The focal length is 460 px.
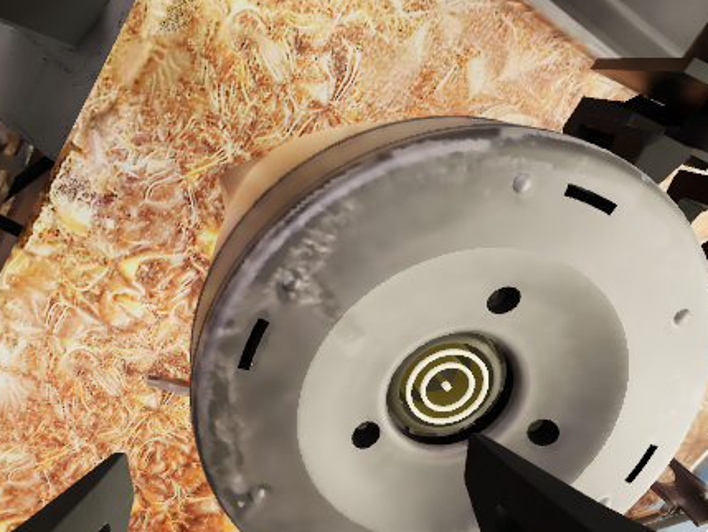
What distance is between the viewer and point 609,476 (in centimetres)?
15.7

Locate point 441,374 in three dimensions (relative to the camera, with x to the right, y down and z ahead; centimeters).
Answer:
(2.4, 3.4, 15.3)

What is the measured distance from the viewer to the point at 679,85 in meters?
0.229

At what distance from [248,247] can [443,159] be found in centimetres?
4.9

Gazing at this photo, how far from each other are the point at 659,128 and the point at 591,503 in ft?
0.681

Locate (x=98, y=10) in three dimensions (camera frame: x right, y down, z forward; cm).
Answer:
(-45.5, -44.9, 72.1)

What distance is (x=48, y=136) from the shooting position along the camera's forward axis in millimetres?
773

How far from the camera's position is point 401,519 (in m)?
0.146

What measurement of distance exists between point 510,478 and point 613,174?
0.074 m

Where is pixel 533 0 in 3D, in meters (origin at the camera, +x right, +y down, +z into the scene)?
(0.103, -0.163, 0.303)

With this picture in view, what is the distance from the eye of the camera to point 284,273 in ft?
0.352

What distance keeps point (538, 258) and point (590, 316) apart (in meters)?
0.026

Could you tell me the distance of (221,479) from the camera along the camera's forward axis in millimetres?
122

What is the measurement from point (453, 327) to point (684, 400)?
0.239 feet

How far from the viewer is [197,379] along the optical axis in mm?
112

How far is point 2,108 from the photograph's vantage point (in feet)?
2.413

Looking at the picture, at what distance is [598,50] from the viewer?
32.5 cm

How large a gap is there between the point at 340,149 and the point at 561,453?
0.368ft
